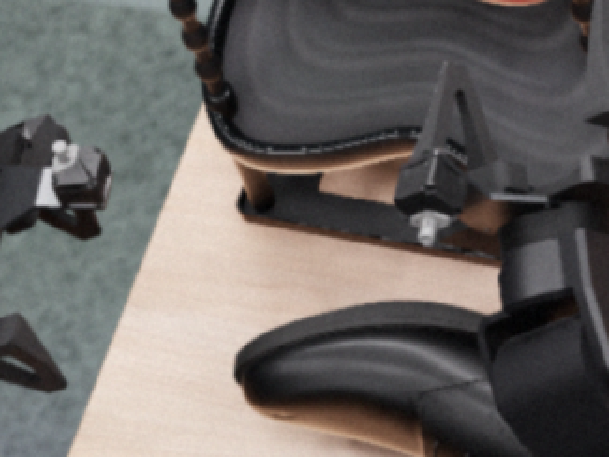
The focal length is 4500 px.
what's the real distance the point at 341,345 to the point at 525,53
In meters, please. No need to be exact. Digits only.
0.2
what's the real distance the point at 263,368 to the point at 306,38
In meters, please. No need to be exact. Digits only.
0.2
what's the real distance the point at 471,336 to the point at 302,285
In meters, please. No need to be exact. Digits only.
0.2
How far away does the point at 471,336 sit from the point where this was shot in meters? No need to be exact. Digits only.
2.5
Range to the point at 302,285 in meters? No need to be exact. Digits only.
2.6
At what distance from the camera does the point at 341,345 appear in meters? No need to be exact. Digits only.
2.5
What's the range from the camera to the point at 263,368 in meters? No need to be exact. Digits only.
2.5
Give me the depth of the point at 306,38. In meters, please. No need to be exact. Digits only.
2.6
